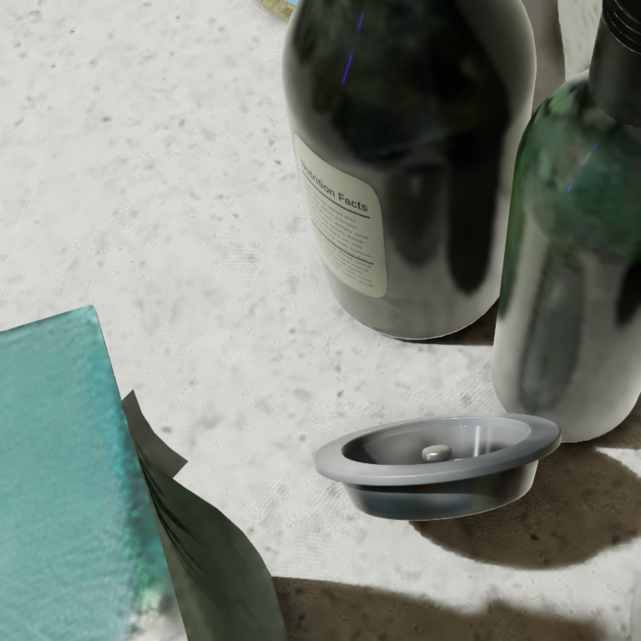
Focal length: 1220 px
Question: What's the as-the-crow-flies distance from point [589, 284] to the round strainer near [413, 479]?
1: 18.0 cm 2: 10.2 cm 3: 56.8 cm 4: 32.0 cm
Answer: 2

Question: Determine the additional camera distance of point [608, 432] over the round strainer near [413, 479].
1: 19.1 cm 2: 9.4 cm 3: 2.3 cm 4: 4.6 cm
Answer: 2

Question: From the viewpoint of this shot, is point [394, 297] under 80 cm away?
1: Yes 2: No
Answer: 1

Question: Which is farther from the spot the photo was taken from, point [589, 284] or point [156, 324]?
1: point [589, 284] 2: point [156, 324]
Answer: 2

Question: what is distance of point [534, 450] to the camera
1: 75.0 cm 2: 45.0 cm
Answer: 2

Question: Is point [310, 474] less than 69 cm away from where the picture was taken?
1: No 2: Yes
Answer: 2

Question: Depth to point [273, 244], please.
1: 22.1 cm 2: 13.6 cm 3: 58.4 cm 4: 35.9 cm
Answer: 3

Question: I need the actual distance from point [394, 297] to point [534, 450], not the on-screen one.
1: 9.5 cm 2: 5.5 cm 3: 3.1 cm 4: 1.8 cm
Answer: 1

